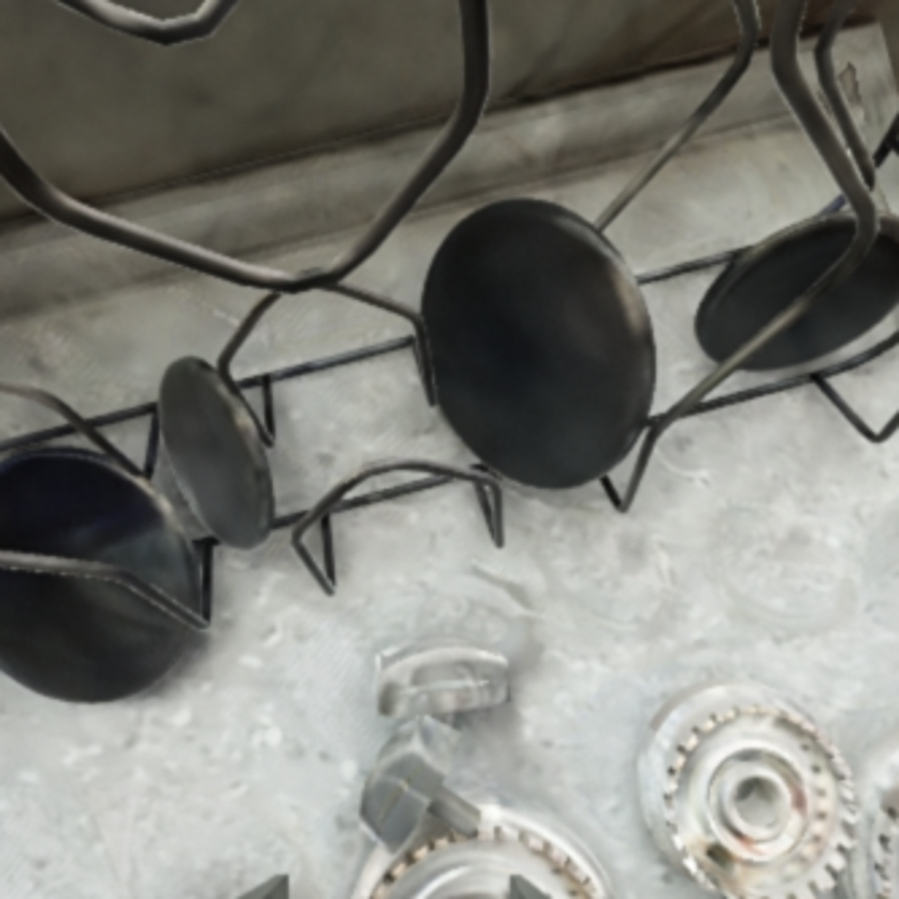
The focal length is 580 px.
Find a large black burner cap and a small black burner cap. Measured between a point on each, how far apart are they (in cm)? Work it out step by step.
Large black burner cap: pixel (519, 355), depth: about 18.7 cm
Small black burner cap: pixel (222, 460), depth: about 18.7 cm
Gap across the image: about 10.2 cm
Depth gap = 18.7 - 18.7 = 0.0 cm
Distance = sqrt(gap across the image^2 + depth gap^2) = sqrt(10.2^2 + 0.0^2) = 10.2 cm
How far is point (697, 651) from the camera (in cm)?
21.9
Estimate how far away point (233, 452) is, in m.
0.180
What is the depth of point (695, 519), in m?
0.225
